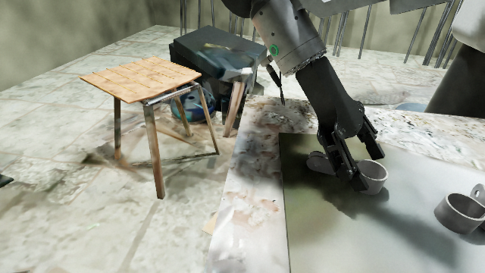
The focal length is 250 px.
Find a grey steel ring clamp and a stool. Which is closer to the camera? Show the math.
Grey steel ring clamp: pixel (472, 209), depth ≈ 27.0 cm
Stool: pixel (116, 80), depth ≈ 120.5 cm
Depths: 27.0 < 120.5
Closer: grey steel ring clamp
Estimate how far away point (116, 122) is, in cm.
134.6
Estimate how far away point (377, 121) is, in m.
0.450
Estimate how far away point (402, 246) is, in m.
0.246
